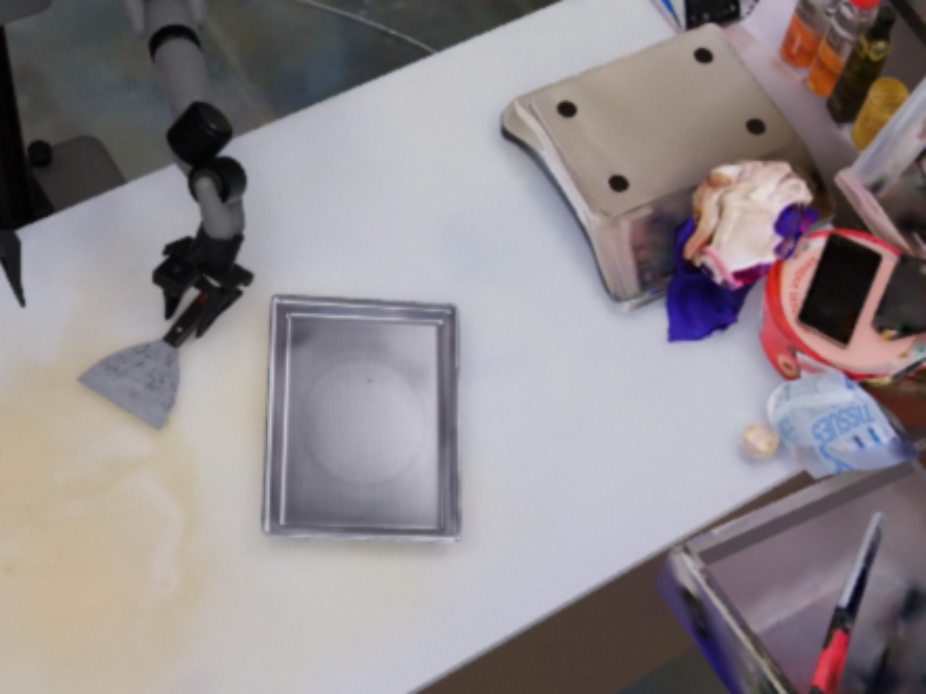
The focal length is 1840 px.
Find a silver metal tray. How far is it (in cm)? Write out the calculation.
Pixel: (362, 366)
Edge pixels: (265, 415), (459, 422)
Size in the image = sqrt((459 - 265)^2 + (422 - 415)^2) = 194 px
Physical size: about 24.2 cm
Depth = focal length * physical size / size in the image = 1840 * 24.2 / 194 = 229.5 cm
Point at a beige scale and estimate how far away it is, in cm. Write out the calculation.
Pixel: (613, 132)
Edge pixels: (566, 207), (781, 112)
Size in the image = sqrt((781 - 566)^2 + (207 - 112)^2) = 235 px
Physical size: about 33.9 cm
Depth = focal length * physical size / size in the image = 1840 * 33.9 / 235 = 265.4 cm
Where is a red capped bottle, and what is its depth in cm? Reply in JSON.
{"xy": [818, 78], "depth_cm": 269.8}
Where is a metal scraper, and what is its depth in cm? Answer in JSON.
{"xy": [134, 368], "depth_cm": 232.2}
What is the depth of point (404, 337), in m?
2.40
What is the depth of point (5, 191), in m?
2.89
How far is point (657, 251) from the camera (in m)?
2.49
